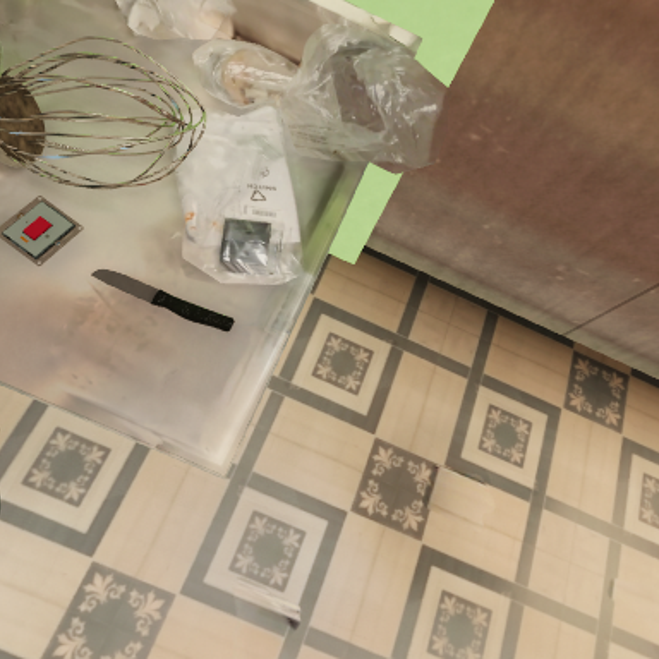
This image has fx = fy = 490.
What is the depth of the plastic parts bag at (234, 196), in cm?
79.8
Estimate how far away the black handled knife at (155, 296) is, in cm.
69.9
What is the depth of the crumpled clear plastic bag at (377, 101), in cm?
83.8
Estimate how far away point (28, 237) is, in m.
0.69
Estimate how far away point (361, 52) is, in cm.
77.4
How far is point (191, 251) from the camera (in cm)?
75.5
